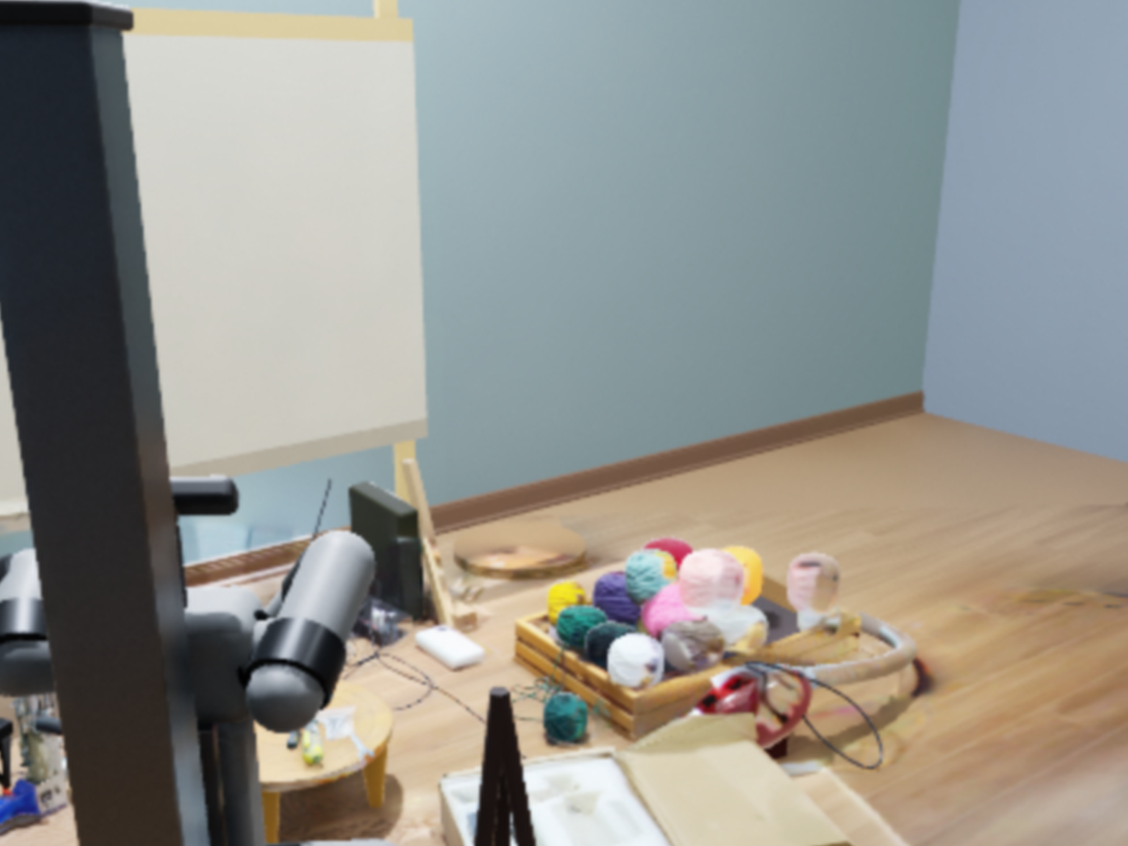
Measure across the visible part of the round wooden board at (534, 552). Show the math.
Actual size ~ 34.0 cm
Opposite edges: (453, 552), (586, 552)
Size in the image = 586 - 453 = 133 px
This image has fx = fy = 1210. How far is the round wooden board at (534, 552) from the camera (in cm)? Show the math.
Depth = focal length * actual size / size in the image = 1210 * 34.0 / 133 = 309.3 cm
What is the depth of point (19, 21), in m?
0.940
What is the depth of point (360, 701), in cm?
211.0
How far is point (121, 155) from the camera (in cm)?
102.9
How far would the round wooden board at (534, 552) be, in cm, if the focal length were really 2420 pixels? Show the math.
Depth = focal length * actual size / size in the image = 2420 * 34.0 / 133 = 618.6 cm
